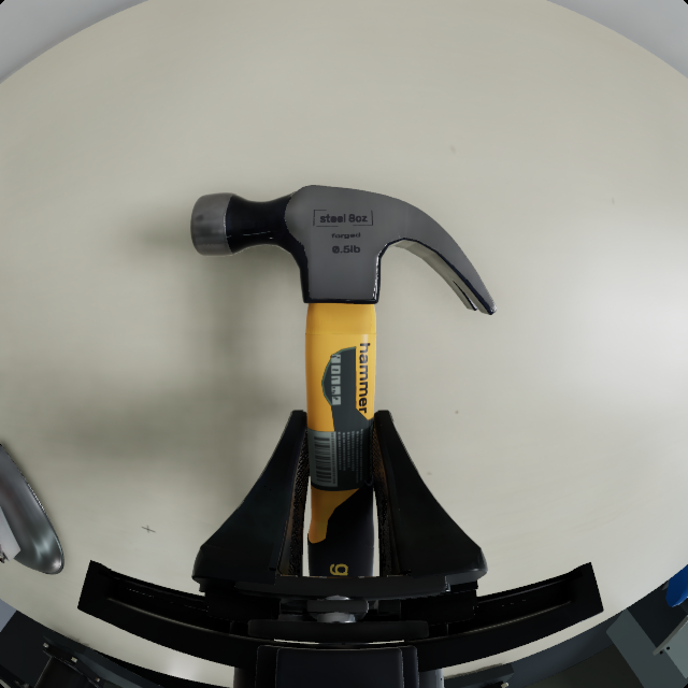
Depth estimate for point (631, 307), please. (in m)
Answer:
About 0.162 meters.
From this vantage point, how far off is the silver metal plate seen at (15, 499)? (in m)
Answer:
It's 0.161 meters away.
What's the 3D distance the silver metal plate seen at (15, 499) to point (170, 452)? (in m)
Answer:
Around 0.191 meters, point to point.
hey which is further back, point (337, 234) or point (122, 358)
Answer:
My answer is point (122, 358).
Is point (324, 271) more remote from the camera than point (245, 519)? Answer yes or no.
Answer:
yes
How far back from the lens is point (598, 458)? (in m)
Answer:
Approximately 0.184 meters.
